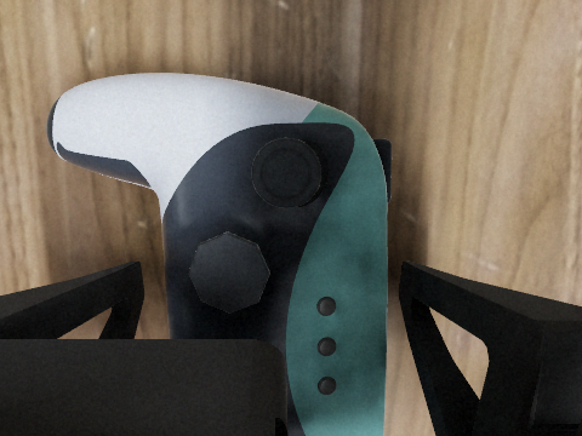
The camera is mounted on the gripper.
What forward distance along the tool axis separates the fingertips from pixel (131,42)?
Around 1.4 in forward.
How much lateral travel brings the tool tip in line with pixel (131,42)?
About 1.9 in left.
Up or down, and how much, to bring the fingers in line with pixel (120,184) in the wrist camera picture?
Moving 1.0 in up aligns it.
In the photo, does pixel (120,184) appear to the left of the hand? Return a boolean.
True
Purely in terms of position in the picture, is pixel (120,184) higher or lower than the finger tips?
In the picture, pixel (120,184) appears higher than the finger tips.
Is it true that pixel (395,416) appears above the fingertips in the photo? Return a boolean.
False.
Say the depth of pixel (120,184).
It's 6.6 in away.
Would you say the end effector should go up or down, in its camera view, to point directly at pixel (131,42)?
I'd say up.
